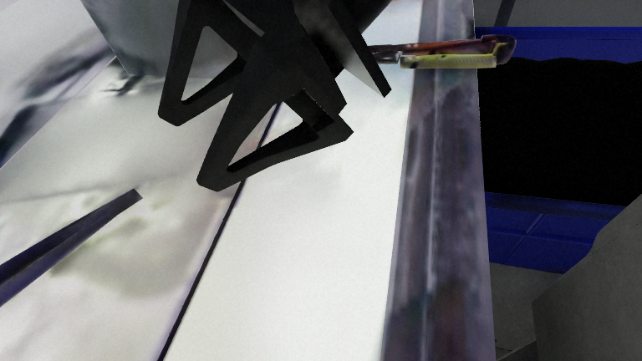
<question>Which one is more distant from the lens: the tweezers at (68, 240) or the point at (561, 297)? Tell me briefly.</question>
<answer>Looks like the point at (561, 297).</answer>
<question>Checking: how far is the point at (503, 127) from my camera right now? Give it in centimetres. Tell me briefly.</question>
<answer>Looks like 71.0 cm.</answer>
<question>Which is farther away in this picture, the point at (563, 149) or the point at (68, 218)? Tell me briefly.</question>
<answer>The point at (563, 149).</answer>
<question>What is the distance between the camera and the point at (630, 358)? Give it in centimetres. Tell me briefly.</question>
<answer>I'd say 19.4 cm.</answer>
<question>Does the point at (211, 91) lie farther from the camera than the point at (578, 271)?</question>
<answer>no</answer>
